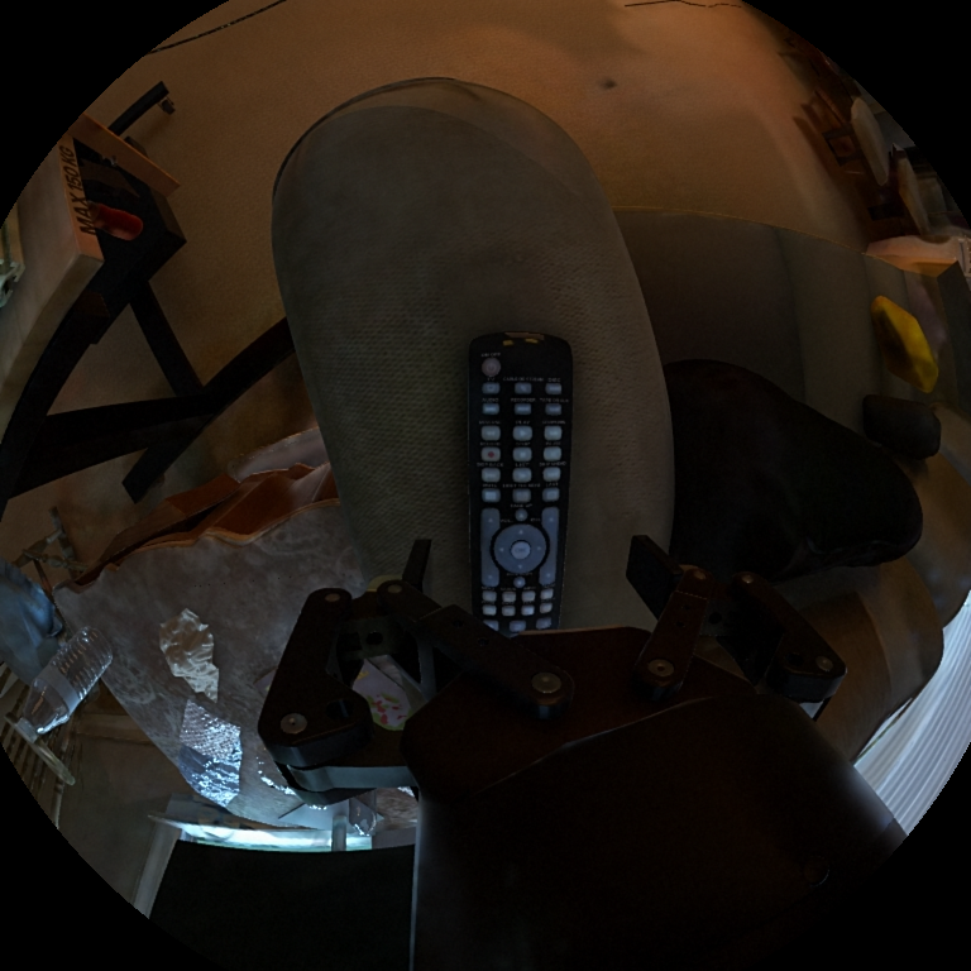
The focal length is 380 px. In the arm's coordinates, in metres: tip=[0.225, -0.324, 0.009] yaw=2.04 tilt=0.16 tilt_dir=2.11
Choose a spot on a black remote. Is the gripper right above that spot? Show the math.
Black remote: at (522, 479)
Where the gripper would land: (524, 539)
Gap right in the image ≈ -0.001 m
Gap up in the image ≈ 0.029 m
Image right, in the arm's axes = (cos(yaw), sin(yaw)) = (cos(2.04), sin(2.04)) = (-0.452, 0.892)
Image up, in the arm's axes = (-sin(yaw), cos(yaw)) = (-0.892, -0.452)
Move = gap right × image right + gap up × image up = -0.001 × (-0.452, 0.892) + 0.029 × (-0.892, -0.452) = (-0.025, -0.014) m
Target = tip + move = (0.225, -0.324) + (-0.025, -0.014) = (0.200, -0.338) m
Distance to move = √((-0.025)² + (-0.014)²) = 0.029 m
Lined up (within 0.02 m)? 0.029 ≥ 0.02, so no
